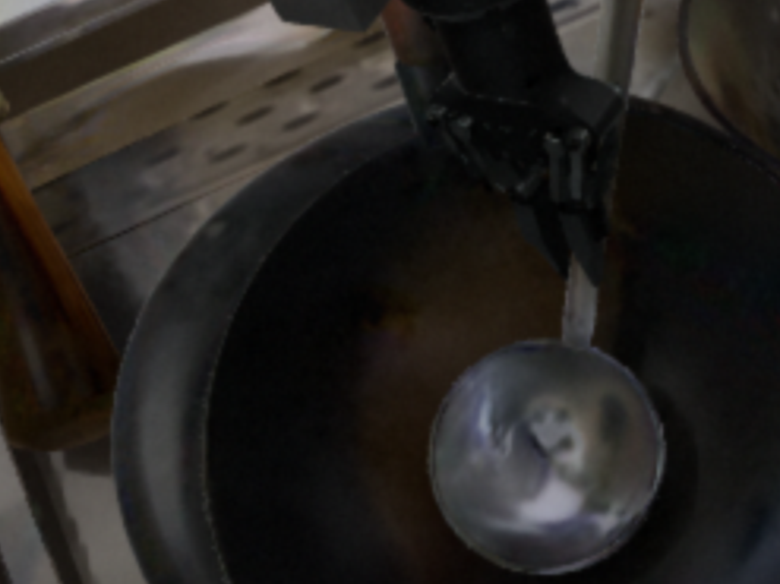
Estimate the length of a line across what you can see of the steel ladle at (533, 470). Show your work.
Physical size ≈ 12.0 cm
Opposite edges: (467, 542), (628, 369)
Size in the image = √((628 − 467)² + (542 − 369)²) = 236 px
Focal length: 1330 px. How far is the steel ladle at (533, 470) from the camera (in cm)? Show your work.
Distance = focal length × physical size / size in the image = 1330 × 12.0 / 236 = 67.6 cm
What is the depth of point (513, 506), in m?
0.698
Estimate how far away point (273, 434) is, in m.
0.683
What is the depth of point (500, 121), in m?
0.598
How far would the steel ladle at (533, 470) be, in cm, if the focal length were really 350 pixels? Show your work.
Distance = focal length × physical size / size in the image = 350 × 12.0 / 236 = 17.8 cm
